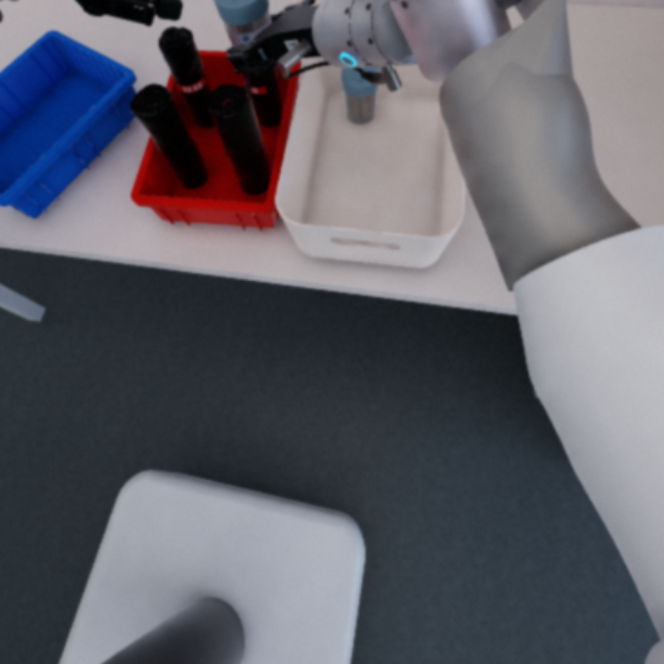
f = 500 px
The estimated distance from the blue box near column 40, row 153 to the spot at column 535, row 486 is 120 cm.
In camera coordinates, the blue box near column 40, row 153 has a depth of 67 cm.
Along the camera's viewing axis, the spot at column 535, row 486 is 125 cm out.
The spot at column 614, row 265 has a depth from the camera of 20 cm.
